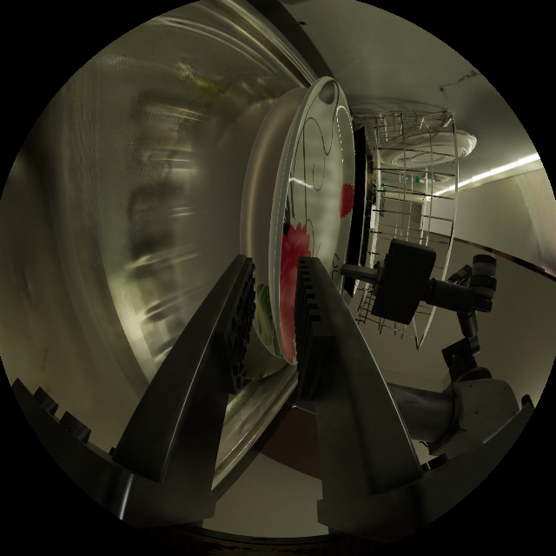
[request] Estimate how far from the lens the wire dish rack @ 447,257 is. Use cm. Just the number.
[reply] 29.4
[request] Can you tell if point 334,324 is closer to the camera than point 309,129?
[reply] yep
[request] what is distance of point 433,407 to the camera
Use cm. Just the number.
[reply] 33.4
